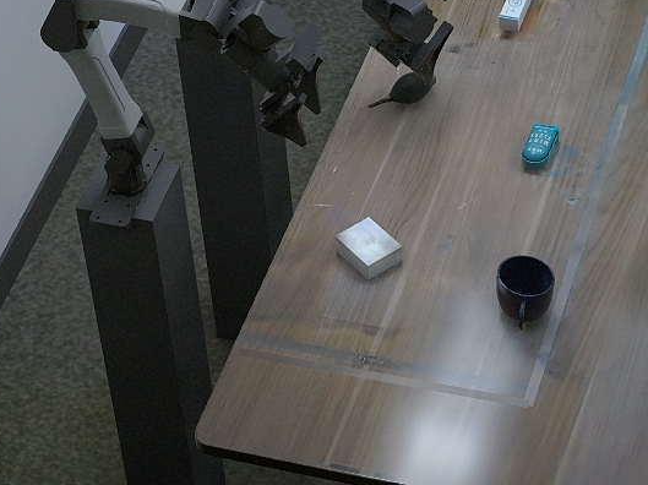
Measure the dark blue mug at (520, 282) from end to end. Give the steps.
Real size ≈ 10.7 cm
Edges: (501, 262), (547, 311)
Size in the image = √((547 − 501)² + (311 − 262)²) = 67 px
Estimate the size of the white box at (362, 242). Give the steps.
Real size ≈ 9.9 cm
Edges: (347, 229), (390, 268)
Size in the image = √((390 − 347)² + (268 − 229)²) = 58 px
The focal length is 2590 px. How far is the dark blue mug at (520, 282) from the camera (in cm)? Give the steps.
Depth = focal length × real size / size in the image = 2590 × 10.7 / 67 = 413.6 cm
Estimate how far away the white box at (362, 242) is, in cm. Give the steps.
Depth = focal length × real size / size in the image = 2590 × 9.9 / 58 = 442.1 cm
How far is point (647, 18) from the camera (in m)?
4.598
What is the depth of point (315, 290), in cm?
421.3
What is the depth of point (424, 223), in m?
4.295
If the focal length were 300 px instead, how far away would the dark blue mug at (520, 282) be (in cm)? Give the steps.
Depth = focal length × real size / size in the image = 300 × 10.7 / 67 = 47.9 cm
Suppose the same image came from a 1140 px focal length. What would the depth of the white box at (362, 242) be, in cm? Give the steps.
Depth = focal length × real size / size in the image = 1140 × 9.9 / 58 = 194.6 cm
